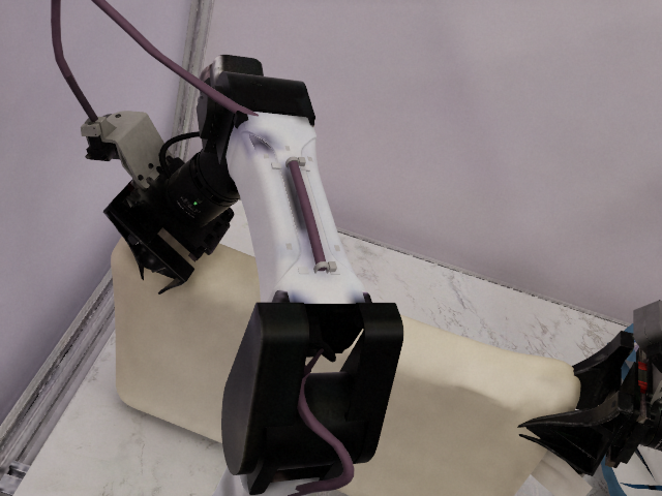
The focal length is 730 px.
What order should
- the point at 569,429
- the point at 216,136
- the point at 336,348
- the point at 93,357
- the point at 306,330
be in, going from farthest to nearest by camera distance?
the point at 93,357, the point at 569,429, the point at 216,136, the point at 336,348, the point at 306,330

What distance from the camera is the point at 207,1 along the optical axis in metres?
1.14

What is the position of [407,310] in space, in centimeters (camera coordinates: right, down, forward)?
(12.7, 10.4, 121.4)

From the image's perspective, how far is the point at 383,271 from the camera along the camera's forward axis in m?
1.28

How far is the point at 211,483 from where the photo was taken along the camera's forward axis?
2.849 ft

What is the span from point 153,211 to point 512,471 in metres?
0.44

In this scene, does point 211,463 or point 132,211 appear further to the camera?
point 211,463

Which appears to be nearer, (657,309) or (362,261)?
(657,309)

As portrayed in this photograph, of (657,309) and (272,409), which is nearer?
(272,409)

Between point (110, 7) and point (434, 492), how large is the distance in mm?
589

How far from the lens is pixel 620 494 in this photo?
91.6 centimetres

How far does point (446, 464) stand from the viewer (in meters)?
0.76

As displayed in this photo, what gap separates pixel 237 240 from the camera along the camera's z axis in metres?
1.24

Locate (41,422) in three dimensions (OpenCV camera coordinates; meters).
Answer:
(-0.363, 0.219, 0.915)

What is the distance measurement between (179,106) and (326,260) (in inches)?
34.05

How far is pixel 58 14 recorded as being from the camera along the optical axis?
1.875 feet

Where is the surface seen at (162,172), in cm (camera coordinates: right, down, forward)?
(-16.0, -7.2, 69.5)

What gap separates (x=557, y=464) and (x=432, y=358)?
0.17 metres

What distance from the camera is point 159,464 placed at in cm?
86.9

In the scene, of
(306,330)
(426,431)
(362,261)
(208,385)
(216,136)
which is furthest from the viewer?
(362,261)

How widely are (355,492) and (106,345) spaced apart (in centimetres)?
39.0

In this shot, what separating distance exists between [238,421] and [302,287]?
93 millimetres

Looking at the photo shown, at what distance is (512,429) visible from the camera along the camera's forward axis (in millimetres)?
696
